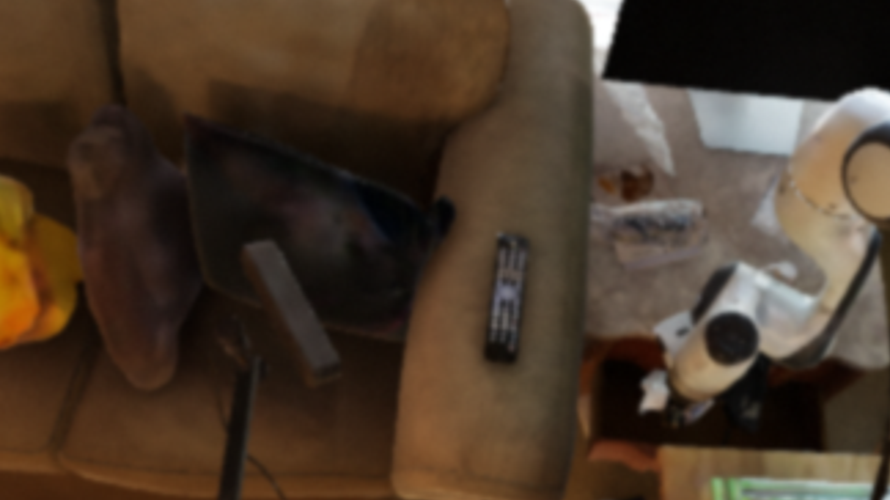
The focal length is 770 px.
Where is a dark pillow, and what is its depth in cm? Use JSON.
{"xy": [119, 193], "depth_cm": 126.0}
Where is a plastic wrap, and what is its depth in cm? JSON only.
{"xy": [652, 125], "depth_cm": 146.4}
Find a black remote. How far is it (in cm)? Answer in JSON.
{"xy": [509, 336], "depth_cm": 111.3}
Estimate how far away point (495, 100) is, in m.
1.344
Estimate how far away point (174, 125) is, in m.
1.395
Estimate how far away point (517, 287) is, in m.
1.148
